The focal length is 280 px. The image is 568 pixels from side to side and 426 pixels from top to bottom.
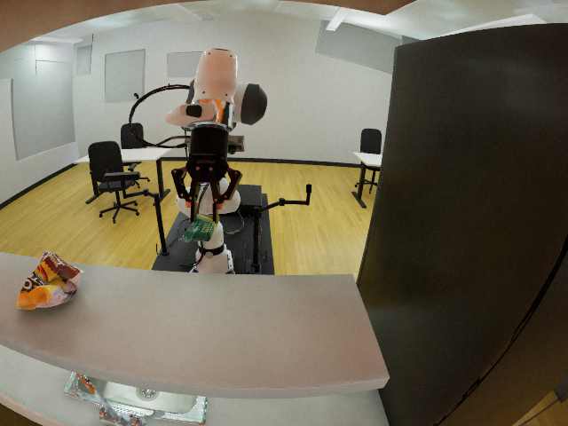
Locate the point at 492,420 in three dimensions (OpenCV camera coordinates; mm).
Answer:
(679, 676, 542)

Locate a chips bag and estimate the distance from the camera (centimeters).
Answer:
[55,281], 31.2 centimeters

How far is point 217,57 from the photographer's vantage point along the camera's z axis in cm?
46.9

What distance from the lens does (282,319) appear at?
357mm

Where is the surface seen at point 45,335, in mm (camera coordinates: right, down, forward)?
(-337, 174, 263)

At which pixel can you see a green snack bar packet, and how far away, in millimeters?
[198, 231], 451 millimeters

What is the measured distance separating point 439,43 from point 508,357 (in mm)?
632

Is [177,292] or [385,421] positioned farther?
[385,421]

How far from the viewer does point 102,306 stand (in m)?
0.335

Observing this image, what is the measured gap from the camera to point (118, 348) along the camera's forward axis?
11.07 inches

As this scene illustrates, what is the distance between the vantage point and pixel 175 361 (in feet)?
0.924

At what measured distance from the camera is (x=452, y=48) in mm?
423

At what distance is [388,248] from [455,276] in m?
0.314

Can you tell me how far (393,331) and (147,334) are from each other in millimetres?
633

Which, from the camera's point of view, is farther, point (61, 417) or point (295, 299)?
point (61, 417)

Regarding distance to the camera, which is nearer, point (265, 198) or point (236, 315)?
point (236, 315)

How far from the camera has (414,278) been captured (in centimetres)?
61.0

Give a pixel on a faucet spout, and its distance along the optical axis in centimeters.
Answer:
(114, 413), 49.4 centimeters

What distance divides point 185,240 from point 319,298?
232mm

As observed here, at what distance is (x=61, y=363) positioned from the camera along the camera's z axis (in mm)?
245
